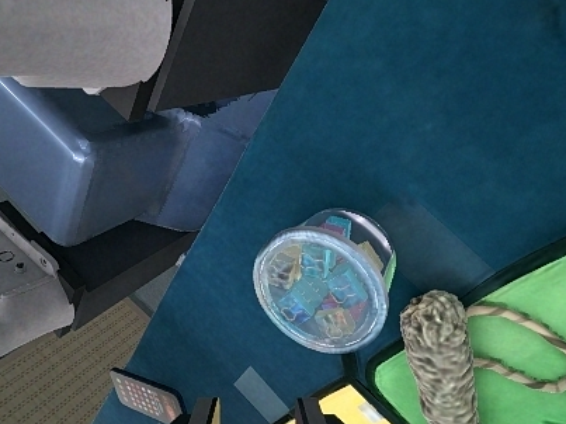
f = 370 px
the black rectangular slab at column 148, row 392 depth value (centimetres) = 58.1
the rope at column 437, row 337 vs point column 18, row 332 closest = rope at column 437, row 337
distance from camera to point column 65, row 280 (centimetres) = 55.9
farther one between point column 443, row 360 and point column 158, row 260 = point column 158, row 260
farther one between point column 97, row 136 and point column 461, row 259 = point column 97, row 136
